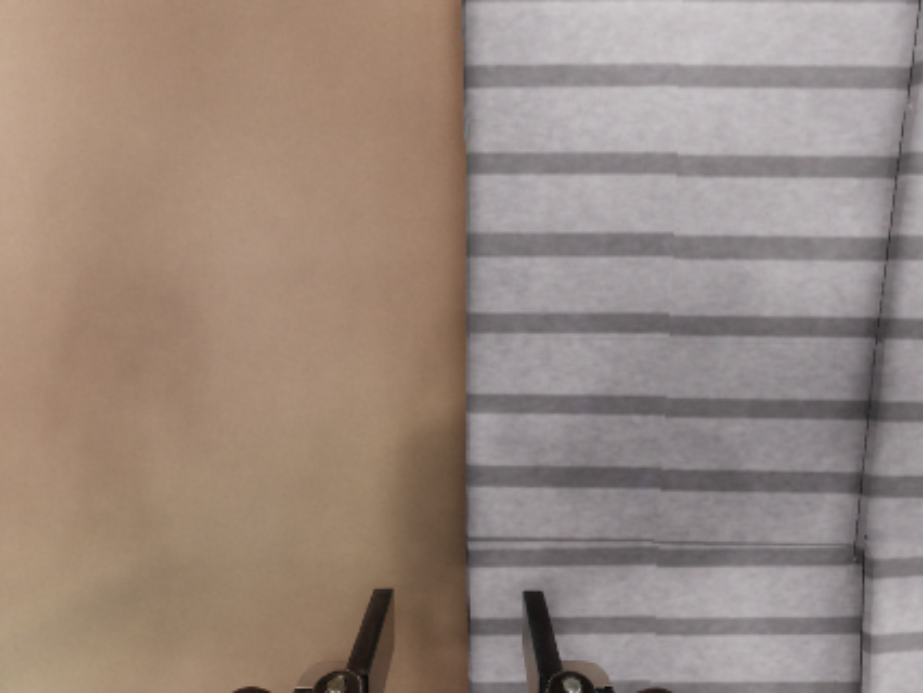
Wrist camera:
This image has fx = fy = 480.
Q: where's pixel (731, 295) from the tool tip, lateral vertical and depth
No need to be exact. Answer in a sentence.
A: For the tool tip to get to pixel (731, 295), move it 4 in to the right, 4 in up and 0 in forward.
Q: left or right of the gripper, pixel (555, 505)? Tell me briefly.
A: Relative to the gripper, pixel (555, 505) is on the right.
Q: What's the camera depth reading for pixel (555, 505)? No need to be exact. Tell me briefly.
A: Along the camera's viewing axis, pixel (555, 505) is 7 in out.
